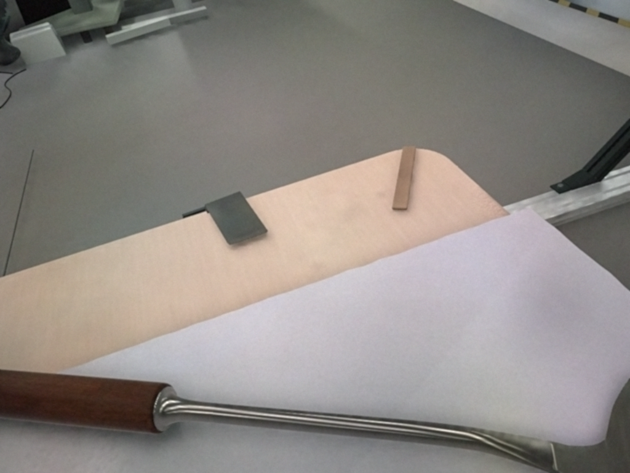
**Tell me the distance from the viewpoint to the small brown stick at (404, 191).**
28.0 cm.

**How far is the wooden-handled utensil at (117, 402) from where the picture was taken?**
15.9 cm.

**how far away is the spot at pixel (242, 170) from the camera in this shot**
154.7 cm.

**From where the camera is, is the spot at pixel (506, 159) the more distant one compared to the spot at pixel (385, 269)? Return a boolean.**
True

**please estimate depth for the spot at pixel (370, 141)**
156.7 cm.

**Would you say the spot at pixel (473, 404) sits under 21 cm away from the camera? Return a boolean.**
True

